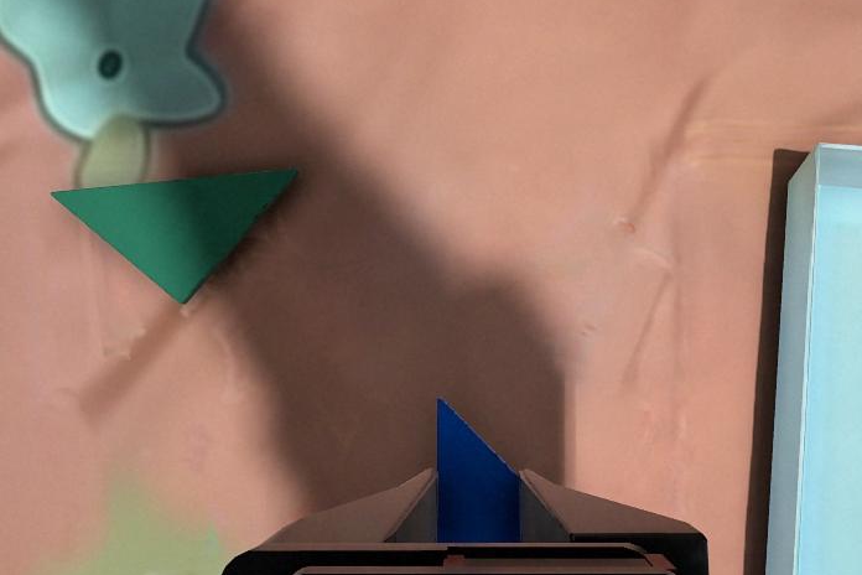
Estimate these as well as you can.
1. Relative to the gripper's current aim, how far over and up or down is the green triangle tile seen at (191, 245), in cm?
9.5 cm to the left and 8.0 cm up
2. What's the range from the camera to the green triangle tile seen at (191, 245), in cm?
23.0 cm
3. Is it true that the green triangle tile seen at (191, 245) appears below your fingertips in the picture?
no
